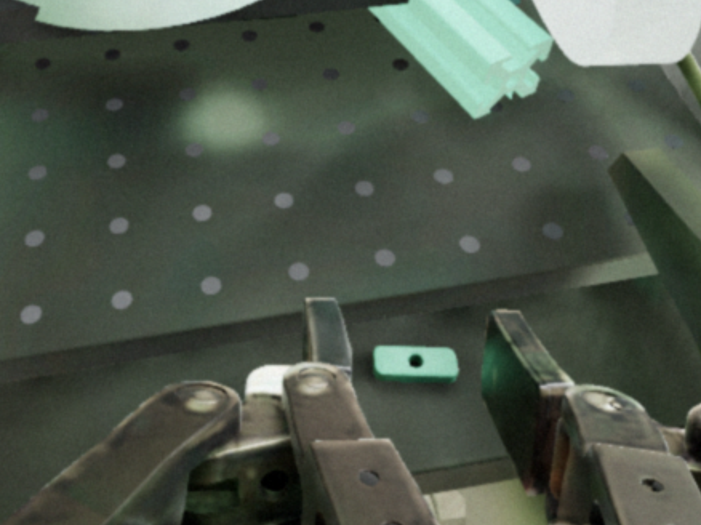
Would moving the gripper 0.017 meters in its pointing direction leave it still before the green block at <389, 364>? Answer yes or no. Yes
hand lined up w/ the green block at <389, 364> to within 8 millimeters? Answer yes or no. No
